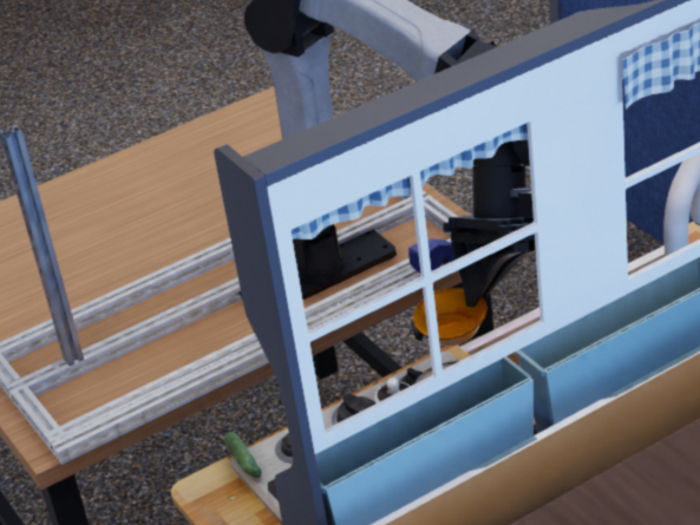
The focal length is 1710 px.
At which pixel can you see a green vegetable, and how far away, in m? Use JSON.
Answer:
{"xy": [237, 447], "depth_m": 1.857}

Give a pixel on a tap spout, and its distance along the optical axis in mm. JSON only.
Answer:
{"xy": [697, 183], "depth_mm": 1801}

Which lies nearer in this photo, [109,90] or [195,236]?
[195,236]

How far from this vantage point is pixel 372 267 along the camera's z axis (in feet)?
7.058

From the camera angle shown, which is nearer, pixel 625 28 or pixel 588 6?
pixel 625 28

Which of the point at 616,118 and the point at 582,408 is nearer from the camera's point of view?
the point at 616,118

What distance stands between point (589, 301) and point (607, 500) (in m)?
0.207

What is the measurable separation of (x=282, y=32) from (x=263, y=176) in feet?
1.740

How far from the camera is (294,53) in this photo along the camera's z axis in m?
1.902

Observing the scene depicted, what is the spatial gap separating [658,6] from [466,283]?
0.449m

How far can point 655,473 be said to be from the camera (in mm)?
1586

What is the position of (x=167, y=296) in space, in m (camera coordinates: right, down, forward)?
(-0.230, 0.043, 2.153)

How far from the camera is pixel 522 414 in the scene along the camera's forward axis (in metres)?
1.698

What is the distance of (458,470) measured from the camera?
1.683 meters

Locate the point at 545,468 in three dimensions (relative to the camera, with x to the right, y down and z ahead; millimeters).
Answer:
(200, 211, 1745)

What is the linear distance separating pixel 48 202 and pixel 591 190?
100.0cm

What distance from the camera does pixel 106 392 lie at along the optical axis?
201.4 cm

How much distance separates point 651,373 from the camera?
1.778 m

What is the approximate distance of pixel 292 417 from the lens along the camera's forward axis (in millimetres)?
1537
